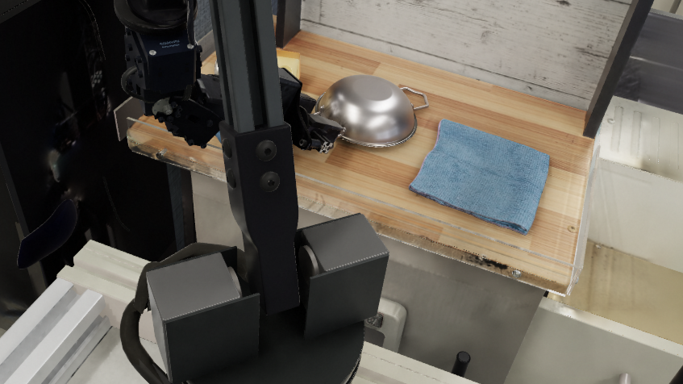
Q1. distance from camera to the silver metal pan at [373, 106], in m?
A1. About 0.586 metres.

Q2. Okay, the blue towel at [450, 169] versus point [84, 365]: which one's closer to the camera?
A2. Point [84, 365].

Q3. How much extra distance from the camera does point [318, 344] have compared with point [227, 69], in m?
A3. About 0.066 metres.

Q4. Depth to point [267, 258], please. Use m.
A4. About 0.297 metres.

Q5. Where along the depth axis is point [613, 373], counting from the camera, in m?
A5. About 0.595 metres.

